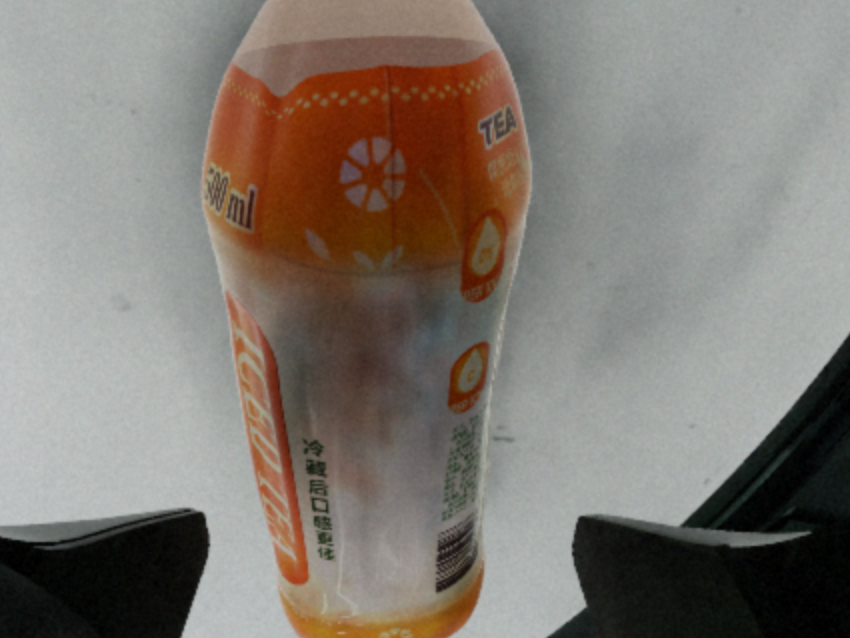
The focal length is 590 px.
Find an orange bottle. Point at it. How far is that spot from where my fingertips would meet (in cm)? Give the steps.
Where the fingertips would meet: pixel (384, 517), depth ≈ 12.3 cm
Orange bottle: pixel (395, 313), depth ≈ 9.3 cm
Forward = object depth - fingertip depth = 9.3 - 12.3 = -3.0 cm
Right of the fingertips ≈ 0.2 cm
Down from the fingertips ≈ -4.9 cm
Total distance = sqrt(forward^2 + right^2 + down^2) = sqrt((-3.0)^2 + 0.2^2 + (-4.9)^2) = 5.7 cm
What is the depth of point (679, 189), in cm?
15.1
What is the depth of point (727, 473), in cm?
20.9
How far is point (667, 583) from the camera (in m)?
0.08
